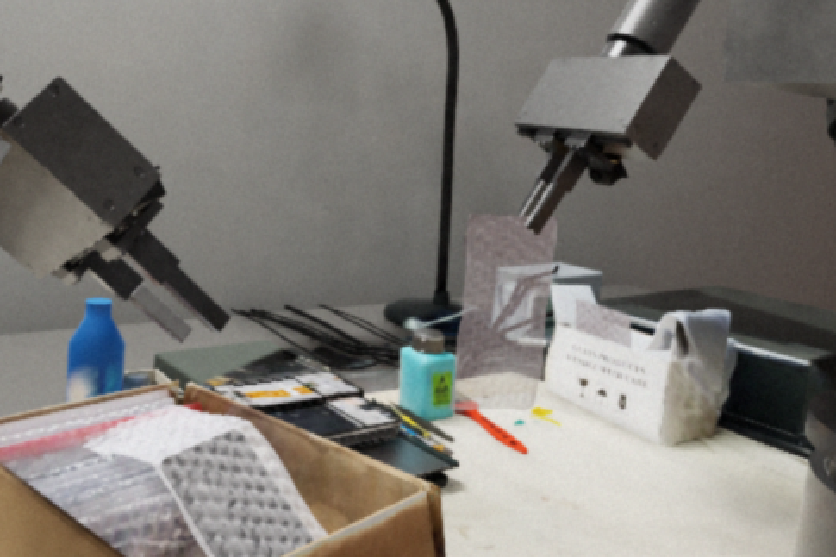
<question>What's the z-distance of the bubble wrap pouch at <504, 254> from the camera? Tell me briefly.</question>
<answer>The distance between the lens and the bubble wrap pouch at <504, 254> is 69.7 centimetres.</answer>
<question>Guess the length of the bubble wrap pouch at <504, 254>. Tell me briefly.</question>
<answer>Measured end to end, the bubble wrap pouch at <504, 254> is approximately 17.1 centimetres.</answer>
<question>How far off is the phone assembly at <269, 390> from whoever took this picture? Tell me briefly.</question>
<answer>In this image, the depth of the phone assembly at <269, 390> is roughly 85.9 centimetres.</answer>
